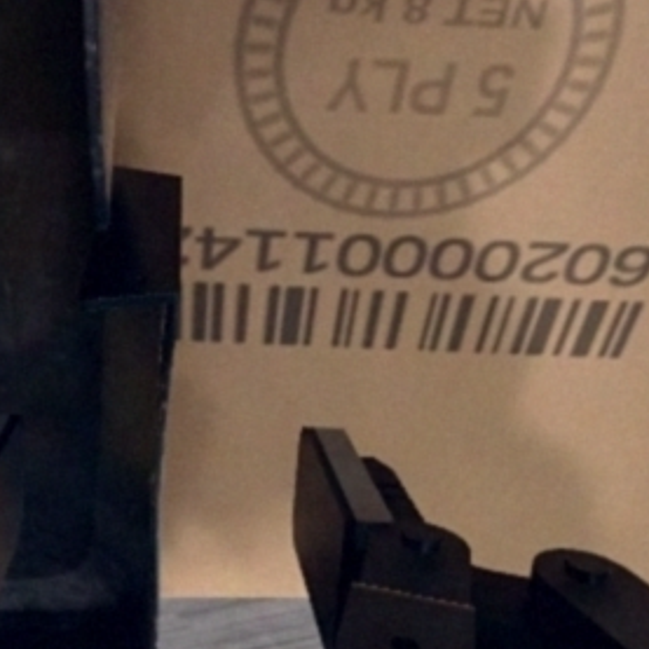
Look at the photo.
**Question:** is the point at (141, 467) closer than 0.1 meters to the camera
**Answer:** no

**Question:** is the point at (502, 397) closer than 0.12 meters to the camera
**Answer:** no

**Question:** is the point at (169, 5) closer than 0.4 meters to the camera
**Answer:** yes

**Question:** is the point at (55, 137) closer than 0.3 meters to the camera
**Answer:** yes

